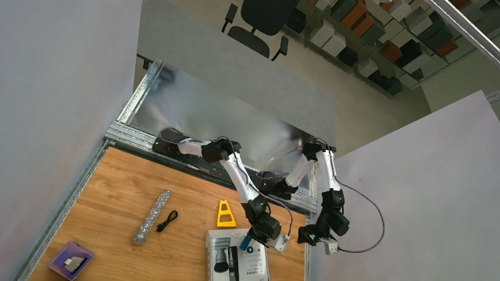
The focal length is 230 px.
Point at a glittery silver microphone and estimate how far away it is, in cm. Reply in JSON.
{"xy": [151, 217], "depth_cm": 93.7}
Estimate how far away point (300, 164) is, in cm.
112.9
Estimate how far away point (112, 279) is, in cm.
82.7
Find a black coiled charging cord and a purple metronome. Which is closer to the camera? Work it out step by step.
Black coiled charging cord: pixel (160, 229), depth: about 95.2 cm
Purple metronome: pixel (69, 254), depth: about 65.7 cm
Depths: 65.7 < 95.2
Closer: purple metronome
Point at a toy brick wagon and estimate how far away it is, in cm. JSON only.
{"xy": [247, 247], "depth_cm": 98.3}
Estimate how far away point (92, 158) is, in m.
1.019
